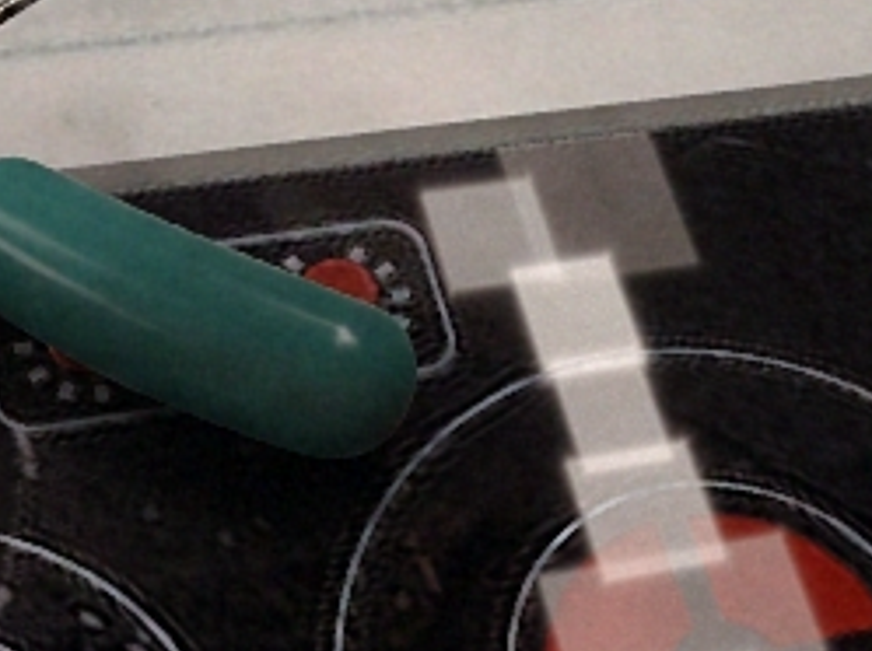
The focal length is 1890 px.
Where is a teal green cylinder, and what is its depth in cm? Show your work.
Pixel: (148, 334)
Edges: (141, 391), (207, 238)
Size in the image = sqrt((207 - 141)^2 + (391 - 238)^2) = 167 px
Physical size ≈ 2.3 cm
Depth = focal length * physical size / size in the image = 1890 * 2.3 / 167 = 26.0 cm
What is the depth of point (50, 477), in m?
0.261
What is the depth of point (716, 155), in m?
0.305
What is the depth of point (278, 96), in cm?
30.6
